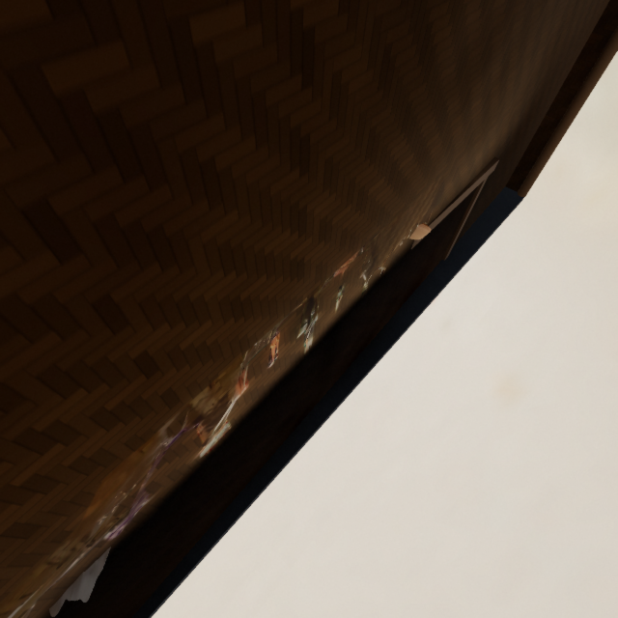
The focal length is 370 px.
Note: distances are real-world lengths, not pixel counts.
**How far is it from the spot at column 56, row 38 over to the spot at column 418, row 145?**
Roughly 89.7 centimetres.

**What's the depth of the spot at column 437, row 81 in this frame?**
The depth is 86.9 centimetres.

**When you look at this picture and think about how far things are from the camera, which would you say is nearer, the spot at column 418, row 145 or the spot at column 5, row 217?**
That would be the spot at column 5, row 217.

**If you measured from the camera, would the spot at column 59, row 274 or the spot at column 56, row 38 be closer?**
The closer one is the spot at column 56, row 38.

